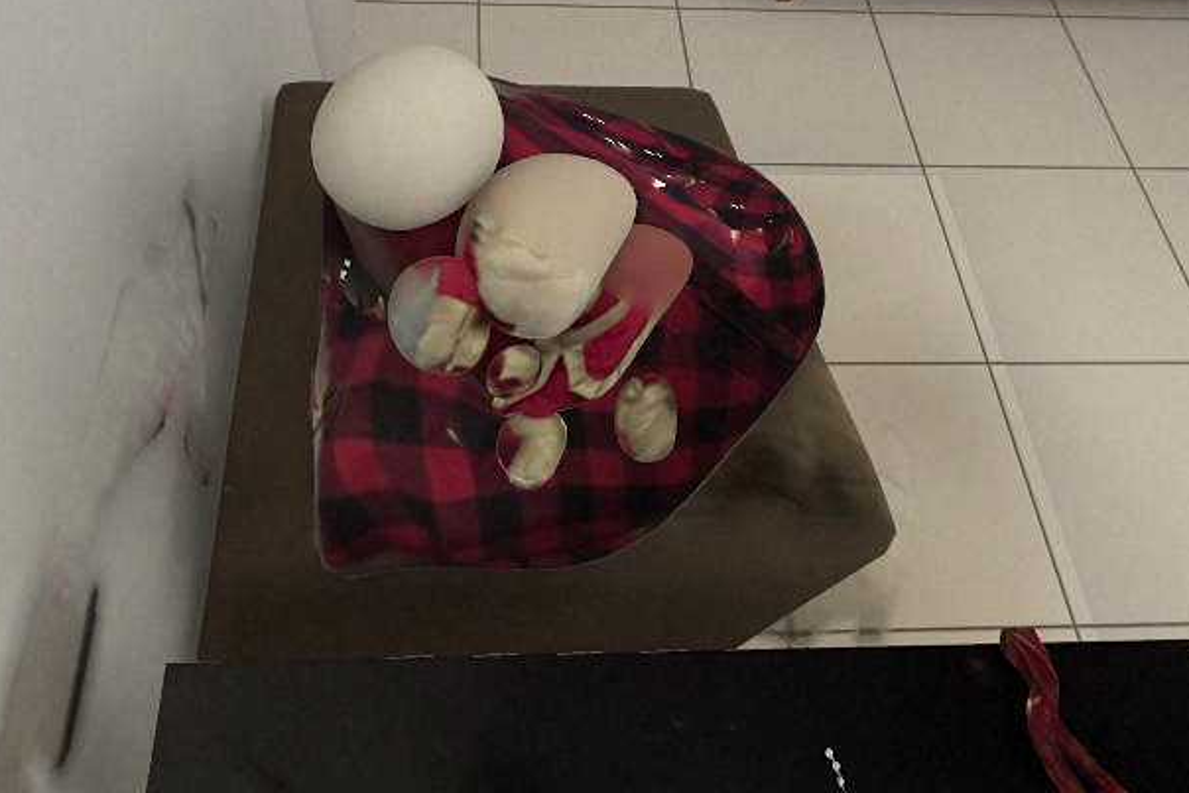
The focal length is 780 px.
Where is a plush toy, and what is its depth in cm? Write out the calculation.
Location: (524, 262)
Endpoints: (340, 79), (616, 383)
Size in pixels = sqrt((616 - 340)^2 + (383 - 79)^2) = 411 px
Physical size: about 24.9 cm
Distance from the camera = focal length * physical size / size in pixels = 780 * 24.9 / 411 = 47.3 cm
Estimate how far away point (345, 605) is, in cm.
67.0
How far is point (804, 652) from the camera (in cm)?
46.2
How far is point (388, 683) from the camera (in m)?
0.444
